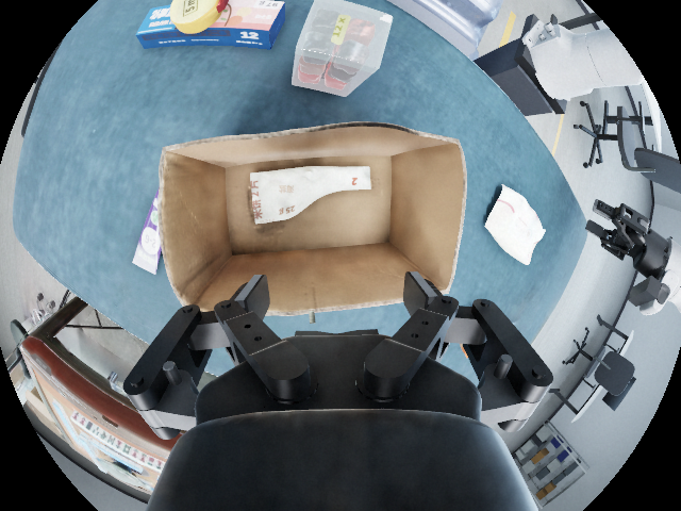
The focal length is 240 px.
the white snack bag at pixel (x=283, y=204) or the clear plastic box at pixel (x=348, y=78) nearer to camera
Tell me briefly.
The clear plastic box.
Give me the range from the camera to the spot at pixel (x=152, y=111). Round it. Tell me briefly.
23 centimeters or so.
How far off is the spot at pixel (x=396, y=355) from whoever took this picture? Round it. Tell me briefly.
Roughly 6 centimeters.
